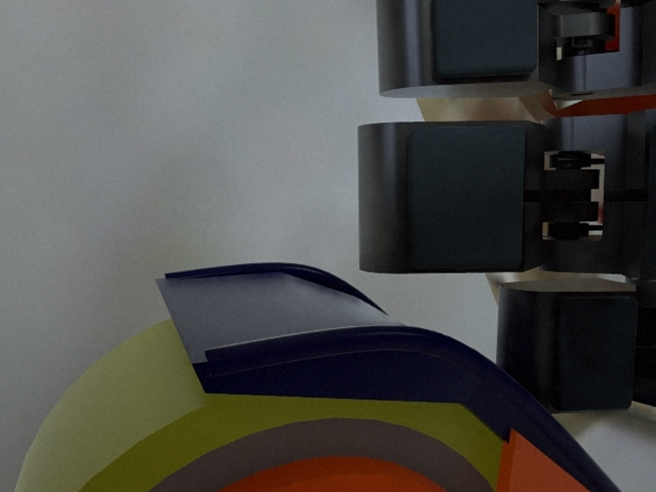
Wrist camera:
How far is the spot at pixel x=415, y=190 from where the picture was taken in cm?
9.9 centimeters

What's farther from the viewpoint: the spot at pixel x=529, y=291 or the spot at pixel x=439, y=233?
the spot at pixel x=529, y=291

What distance separates the spot at pixel x=611, y=161 from the camera in cm?
10.4 centimeters

what depth is the spot at pixel x=422, y=270 at
[cm]
10.2 centimeters

Can you tell how far the spot at pixel x=49, y=458 is from the camera in cm?
10.2 centimeters

What's the distance to the spot at pixel x=329, y=406 from the camera position in cm?
9.2 centimeters

Let me check the distance from the spot at pixel x=529, y=291 to the spot at pixel x=329, y=406. [cm]
5.1 centimeters

What's the length of the vector from the spot at pixel x=611, y=161 to the spot at pixel x=439, y=233 in cm?
3.2 centimeters

